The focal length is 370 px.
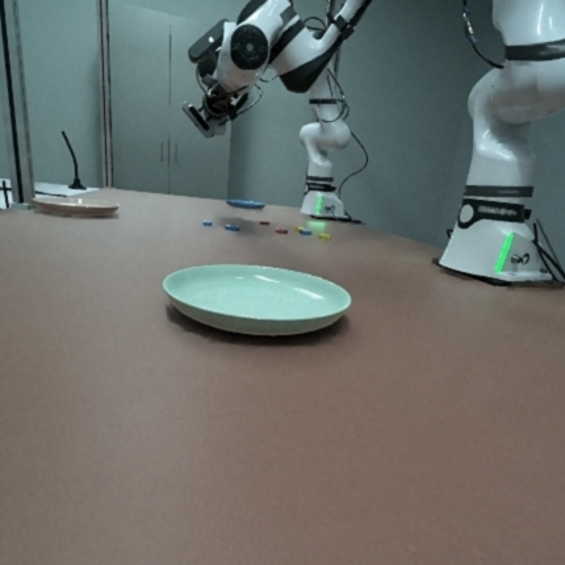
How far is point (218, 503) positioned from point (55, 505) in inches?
2.61

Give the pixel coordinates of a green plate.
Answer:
(229, 285)

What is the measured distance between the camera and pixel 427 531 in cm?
15.5

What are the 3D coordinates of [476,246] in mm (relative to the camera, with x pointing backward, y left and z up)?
(-704, -372, 68)

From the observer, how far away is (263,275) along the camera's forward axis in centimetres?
49.1

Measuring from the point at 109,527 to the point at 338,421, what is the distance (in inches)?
5.22

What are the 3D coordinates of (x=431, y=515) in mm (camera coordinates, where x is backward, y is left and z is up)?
(-163, -69, -107)

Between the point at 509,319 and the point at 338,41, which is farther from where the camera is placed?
the point at 338,41

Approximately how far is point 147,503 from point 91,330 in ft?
0.660

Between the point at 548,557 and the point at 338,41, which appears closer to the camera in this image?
the point at 548,557

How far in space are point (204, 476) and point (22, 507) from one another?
0.072 m

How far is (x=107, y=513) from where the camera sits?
0.151m

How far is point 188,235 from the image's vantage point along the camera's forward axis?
2.821ft

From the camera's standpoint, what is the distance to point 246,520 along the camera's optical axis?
152 millimetres

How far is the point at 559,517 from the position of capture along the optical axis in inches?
6.62

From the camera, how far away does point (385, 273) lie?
686 millimetres

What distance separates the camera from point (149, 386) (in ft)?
0.802

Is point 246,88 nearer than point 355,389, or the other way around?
point 355,389
